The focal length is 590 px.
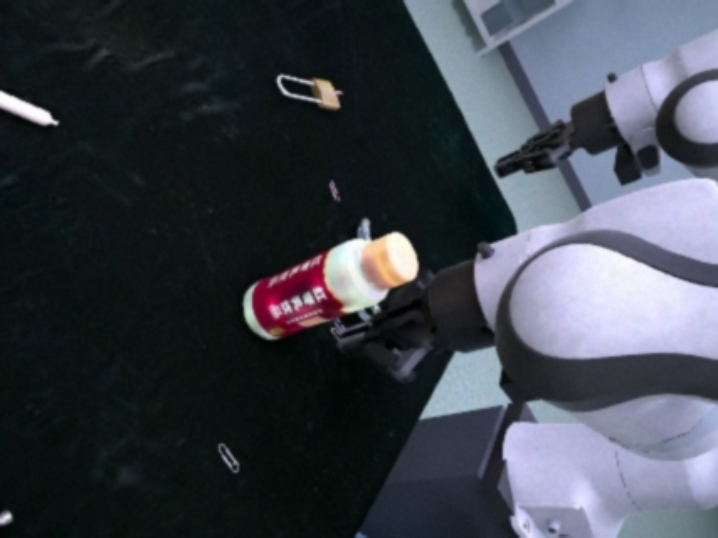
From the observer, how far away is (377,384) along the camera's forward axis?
661 millimetres

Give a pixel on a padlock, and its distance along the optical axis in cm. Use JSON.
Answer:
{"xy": [327, 98], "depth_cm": 73.8}

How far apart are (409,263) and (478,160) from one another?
670 millimetres

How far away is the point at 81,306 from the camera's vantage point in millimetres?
425

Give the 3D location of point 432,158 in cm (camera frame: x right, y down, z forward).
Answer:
(11.8, -17.6, 94.3)

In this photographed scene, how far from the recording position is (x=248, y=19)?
26.93 inches

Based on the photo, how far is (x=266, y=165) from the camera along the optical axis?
0.630m

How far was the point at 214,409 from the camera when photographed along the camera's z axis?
0.486 m

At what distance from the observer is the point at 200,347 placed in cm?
49.4

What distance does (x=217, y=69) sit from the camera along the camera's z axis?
617 millimetres

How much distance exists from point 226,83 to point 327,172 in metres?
0.159

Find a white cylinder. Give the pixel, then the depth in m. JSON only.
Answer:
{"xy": [34, 116], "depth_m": 0.431}

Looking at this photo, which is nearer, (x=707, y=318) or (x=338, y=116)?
(x=707, y=318)

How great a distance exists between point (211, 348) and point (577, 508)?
0.497 meters

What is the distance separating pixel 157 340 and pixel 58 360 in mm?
80

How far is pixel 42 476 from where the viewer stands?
0.371 metres

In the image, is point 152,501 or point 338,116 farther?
point 338,116

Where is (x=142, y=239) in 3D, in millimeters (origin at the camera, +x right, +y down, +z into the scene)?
(-181, -25, 482)

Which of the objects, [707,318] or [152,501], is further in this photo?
[152,501]
